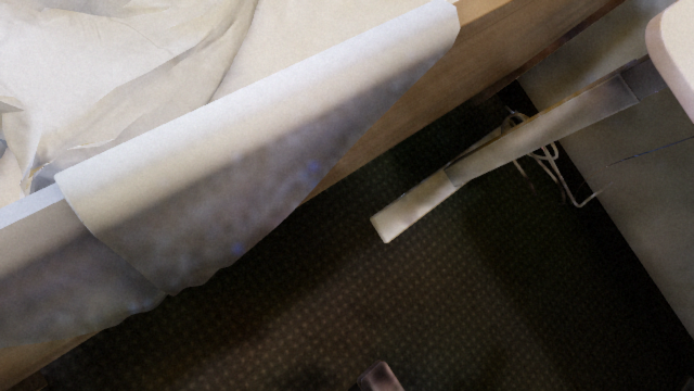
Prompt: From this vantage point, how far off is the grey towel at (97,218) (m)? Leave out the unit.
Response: 0.19

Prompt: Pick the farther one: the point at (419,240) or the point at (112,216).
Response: point at (419,240)

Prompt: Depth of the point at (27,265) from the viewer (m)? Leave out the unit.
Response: 0.18

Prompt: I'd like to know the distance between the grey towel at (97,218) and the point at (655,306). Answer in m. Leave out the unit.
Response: 1.86

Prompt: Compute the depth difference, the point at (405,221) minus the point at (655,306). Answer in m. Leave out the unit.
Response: -0.23

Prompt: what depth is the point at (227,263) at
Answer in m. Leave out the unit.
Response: 0.74

